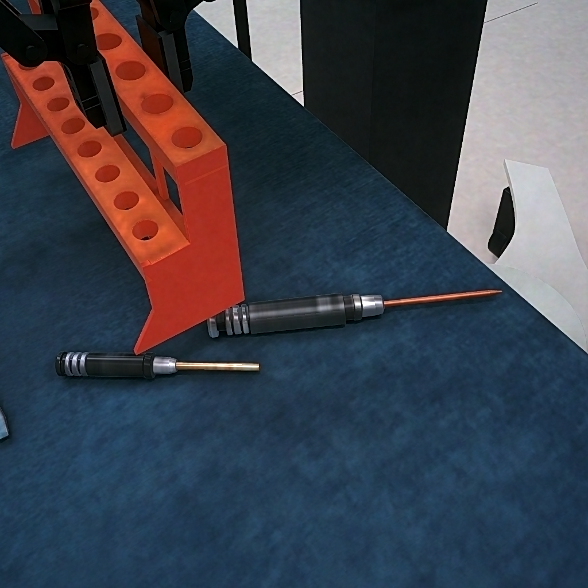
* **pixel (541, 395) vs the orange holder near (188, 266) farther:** pixel (541, 395)
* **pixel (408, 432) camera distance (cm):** 34
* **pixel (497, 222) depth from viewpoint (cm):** 132
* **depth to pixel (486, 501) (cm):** 32
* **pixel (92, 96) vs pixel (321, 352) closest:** pixel (92, 96)
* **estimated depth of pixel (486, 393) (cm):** 36
